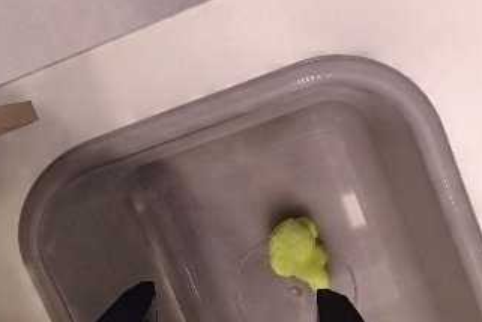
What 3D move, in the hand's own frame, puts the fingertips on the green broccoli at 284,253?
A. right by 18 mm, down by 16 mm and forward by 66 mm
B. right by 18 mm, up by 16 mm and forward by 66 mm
A
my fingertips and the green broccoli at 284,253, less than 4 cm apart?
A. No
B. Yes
A
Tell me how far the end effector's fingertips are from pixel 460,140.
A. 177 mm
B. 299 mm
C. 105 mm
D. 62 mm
C
